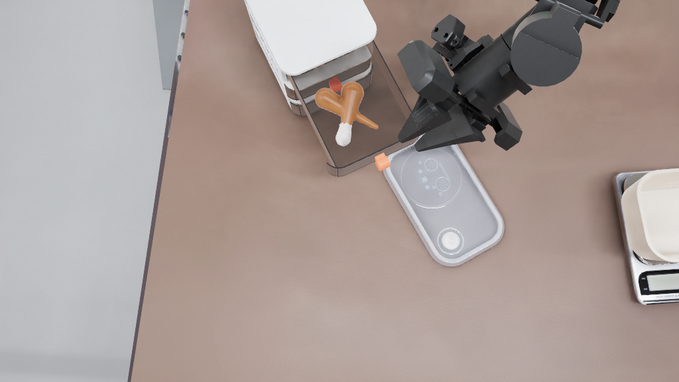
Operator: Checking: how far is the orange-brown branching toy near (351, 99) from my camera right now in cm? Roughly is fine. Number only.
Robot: 68
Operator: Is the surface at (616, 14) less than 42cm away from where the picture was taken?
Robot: no
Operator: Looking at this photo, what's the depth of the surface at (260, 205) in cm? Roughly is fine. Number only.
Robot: 79
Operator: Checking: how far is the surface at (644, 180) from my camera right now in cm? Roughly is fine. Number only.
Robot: 69
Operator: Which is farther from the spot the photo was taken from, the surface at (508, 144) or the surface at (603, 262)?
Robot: surface at (603, 262)
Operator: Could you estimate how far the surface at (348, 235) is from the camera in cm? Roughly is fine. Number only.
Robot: 77
